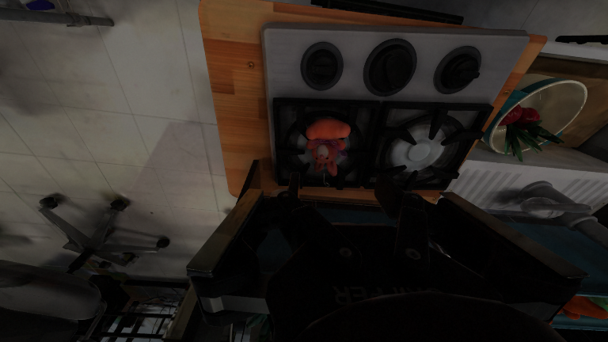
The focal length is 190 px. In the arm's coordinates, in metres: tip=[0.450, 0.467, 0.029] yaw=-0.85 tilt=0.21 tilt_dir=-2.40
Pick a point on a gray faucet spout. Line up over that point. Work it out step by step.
Gray faucet spout: pixel (601, 234)
Where the gripper would land: (328, 139)
Offset right in the image ≈ 0.380 m
Offset up in the image ≈ -0.114 m
Image right, in the arm's axes = (cos(yaw), sin(yaw)) = (cos(-0.85), sin(-0.85)) = (0.660, -0.751)
Image up, in the arm's axes = (-sin(yaw), cos(yaw)) = (0.751, 0.660)
Move = offset right · image right + offset up · image up = 0.380 · (0.660, -0.751) + (-0.114) · (0.751, 0.660) = (0.165, -0.361) m
Goal = tip + move = (0.450, 0.467) + (0.165, -0.361) = (0.615, 0.106) m
Distance to move = √(0.165² + (-0.361)²) = 0.397 m
Lined up before the move (within 0.02 m)? 0.397 ≥ 0.02, so no
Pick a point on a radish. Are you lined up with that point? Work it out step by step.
Radish: pixel (528, 114)
Where the gripper would land: (328, 139)
Offset right in the image ≈ 0.349 m
Offset up in the image ≈ 0.001 m
Image right, in the arm's axes = (cos(yaw), sin(yaw)) = (cos(-0.85), sin(-0.85)) = (0.660, -0.751)
Image up, in the arm's axes = (-sin(yaw), cos(yaw)) = (0.751, 0.660)
Move = offset right · image right + offset up · image up = 0.349 · (0.660, -0.751) + 0.001 · (0.751, 0.660) = (0.231, -0.261) m
Goal = tip + move = (0.450, 0.467) + (0.231, -0.261) = (0.681, 0.206) m
Distance to move = √(0.231² + (-0.261)²) = 0.349 m
Lined up (within 0.02 m)? 0.349 ≥ 0.02, so no
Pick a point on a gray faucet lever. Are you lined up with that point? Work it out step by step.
Gray faucet lever: pixel (539, 203)
Where the gripper would land: (328, 139)
Offset right in the image ≈ 0.332 m
Offset up in the image ≈ -0.101 m
Image right, in the arm's axes = (cos(yaw), sin(yaw)) = (cos(-0.85), sin(-0.85)) = (0.660, -0.751)
Image up, in the arm's axes = (-sin(yaw), cos(yaw)) = (0.751, 0.660)
Move = offset right · image right + offset up · image up = 0.332 · (0.660, -0.751) + (-0.101) · (0.751, 0.660) = (0.143, -0.316) m
Goal = tip + move = (0.450, 0.467) + (0.143, -0.316) = (0.593, 0.151) m
Distance to move = √(0.143² + (-0.316)²) = 0.347 m
Lined up (within 0.02 m)? 0.347 ≥ 0.02, so no
